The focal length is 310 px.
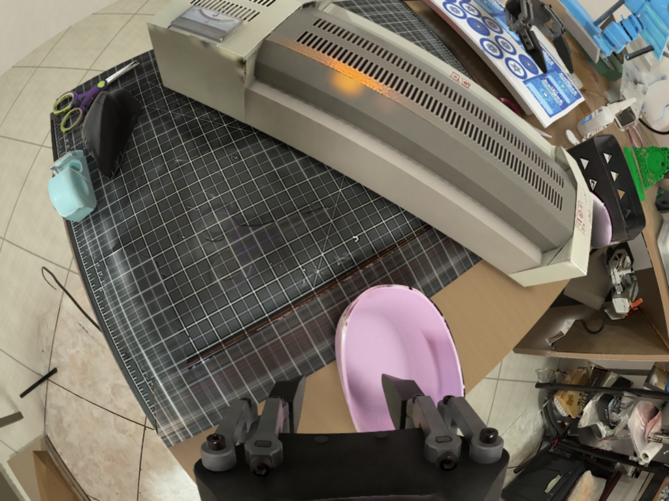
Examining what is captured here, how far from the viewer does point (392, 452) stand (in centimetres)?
8.0

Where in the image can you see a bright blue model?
[595, 41]

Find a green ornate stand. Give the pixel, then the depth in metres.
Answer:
(659, 160), 0.407 metres

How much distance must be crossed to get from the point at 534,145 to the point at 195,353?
409 millimetres

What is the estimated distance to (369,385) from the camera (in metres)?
0.287

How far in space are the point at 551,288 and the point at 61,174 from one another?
0.601m

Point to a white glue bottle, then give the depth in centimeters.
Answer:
[585,128], 45.7 centimeters

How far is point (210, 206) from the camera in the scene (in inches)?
11.40

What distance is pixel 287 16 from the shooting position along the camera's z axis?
0.748 ft

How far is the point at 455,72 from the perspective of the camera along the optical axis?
0.317 metres

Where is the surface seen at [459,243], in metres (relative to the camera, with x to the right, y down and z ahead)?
(0.145, -0.008, 0.343)

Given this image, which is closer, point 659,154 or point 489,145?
point 489,145

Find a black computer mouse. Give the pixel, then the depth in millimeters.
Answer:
(108, 122), 236 millimeters

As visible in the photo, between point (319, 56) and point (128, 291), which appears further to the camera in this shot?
point (128, 291)

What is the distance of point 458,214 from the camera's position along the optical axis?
0.287 metres

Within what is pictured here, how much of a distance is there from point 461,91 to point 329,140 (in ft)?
0.472

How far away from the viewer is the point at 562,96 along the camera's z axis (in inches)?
15.32

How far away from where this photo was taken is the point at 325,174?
0.323 meters

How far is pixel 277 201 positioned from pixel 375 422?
0.234m

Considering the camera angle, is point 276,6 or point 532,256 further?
point 532,256

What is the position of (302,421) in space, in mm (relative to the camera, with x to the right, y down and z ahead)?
(-31, 165, 270)

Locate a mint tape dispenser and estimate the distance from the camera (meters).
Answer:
(76, 178), 0.226 meters
